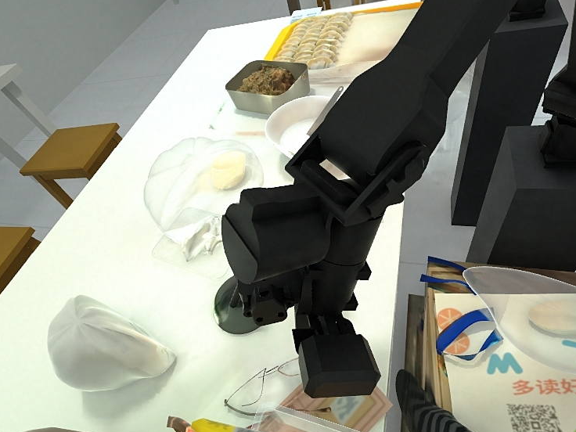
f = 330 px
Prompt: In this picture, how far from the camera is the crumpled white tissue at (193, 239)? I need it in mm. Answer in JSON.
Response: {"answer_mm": 551}

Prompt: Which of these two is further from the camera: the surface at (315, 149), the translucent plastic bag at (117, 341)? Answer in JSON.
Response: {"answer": "translucent plastic bag at (117, 341)"}

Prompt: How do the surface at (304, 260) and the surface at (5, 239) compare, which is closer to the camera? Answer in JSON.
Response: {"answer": "surface at (304, 260)"}

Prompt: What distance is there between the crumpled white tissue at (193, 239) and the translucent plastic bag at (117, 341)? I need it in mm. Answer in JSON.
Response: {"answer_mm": 197}

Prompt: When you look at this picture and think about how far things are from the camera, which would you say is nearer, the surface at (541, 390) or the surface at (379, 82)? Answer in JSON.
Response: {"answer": "surface at (379, 82)"}

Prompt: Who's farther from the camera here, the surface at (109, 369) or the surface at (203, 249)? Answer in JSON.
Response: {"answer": "surface at (203, 249)"}

